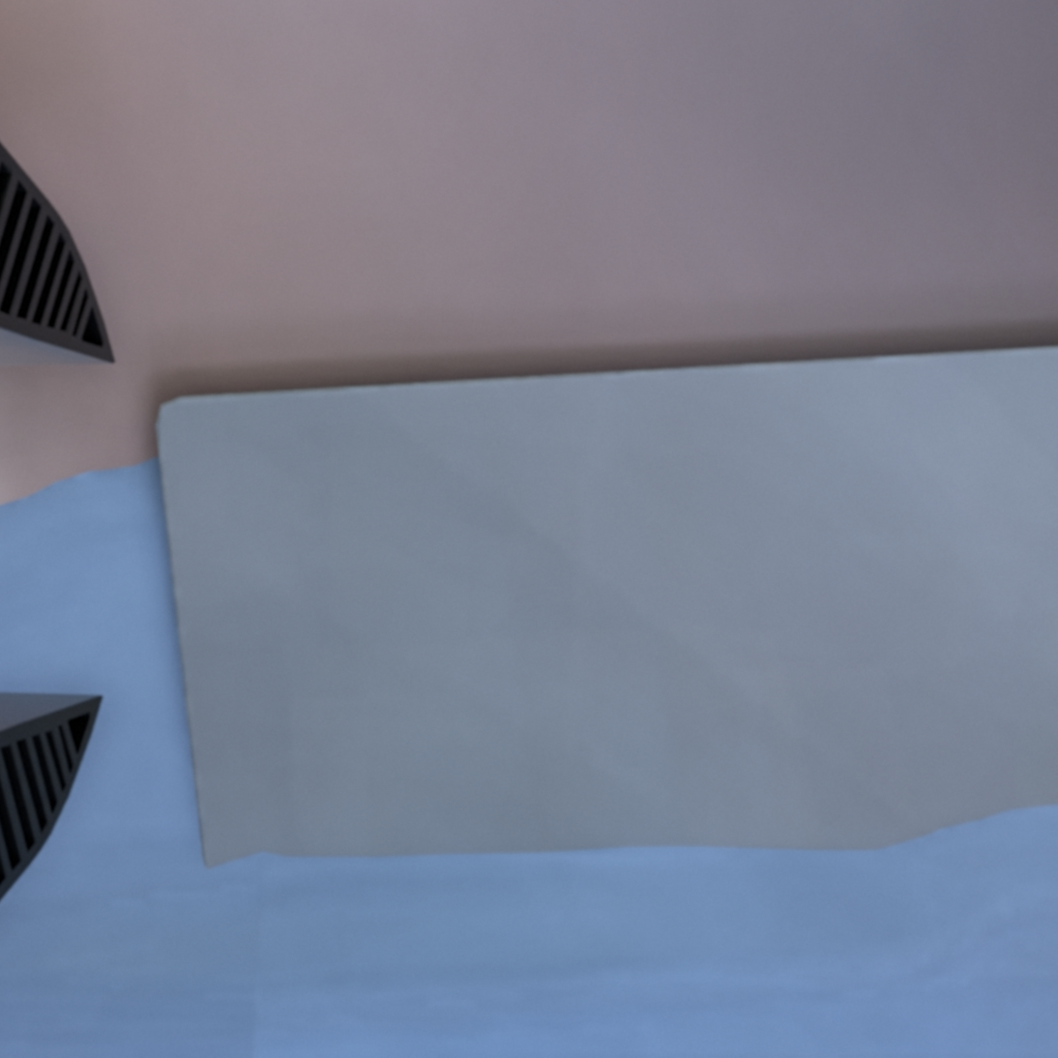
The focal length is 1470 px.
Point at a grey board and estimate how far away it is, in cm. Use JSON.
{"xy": [361, 679], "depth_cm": 21.7}
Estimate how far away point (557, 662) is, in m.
0.222
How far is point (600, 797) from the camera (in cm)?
22.3
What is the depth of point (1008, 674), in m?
0.234
